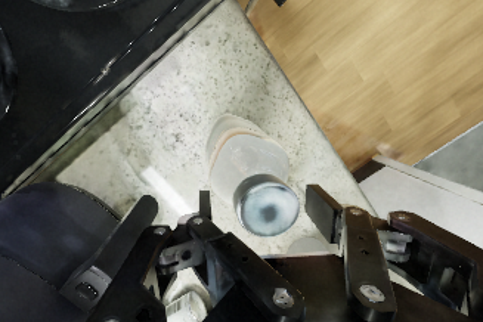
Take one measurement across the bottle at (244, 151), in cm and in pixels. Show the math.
Physical size: about 6.4 cm
Edge pixels: (208, 167), (274, 140)
Apparent size = sqrt((274 - 208)^2 + (167 - 140)^2) = 71 px
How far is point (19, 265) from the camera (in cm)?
21.7
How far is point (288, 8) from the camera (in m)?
1.059
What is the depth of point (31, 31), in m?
0.255
